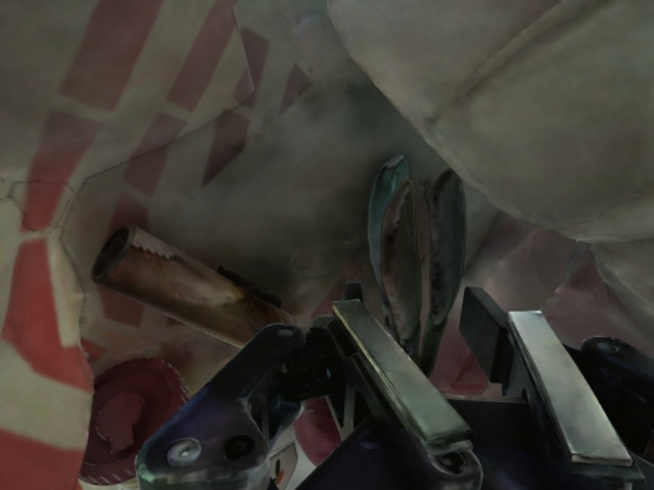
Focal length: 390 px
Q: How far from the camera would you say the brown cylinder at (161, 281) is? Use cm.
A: That's 14.2 cm.
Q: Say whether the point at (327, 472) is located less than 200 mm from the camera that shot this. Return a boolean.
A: True
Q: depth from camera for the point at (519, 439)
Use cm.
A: Roughly 8.1 cm from the viewpoint.
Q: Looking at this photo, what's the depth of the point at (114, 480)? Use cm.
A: The point at (114, 480) sits about 14.4 cm away.
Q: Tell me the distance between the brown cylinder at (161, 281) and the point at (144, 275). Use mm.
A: approx 7 mm
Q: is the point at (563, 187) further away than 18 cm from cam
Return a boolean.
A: False
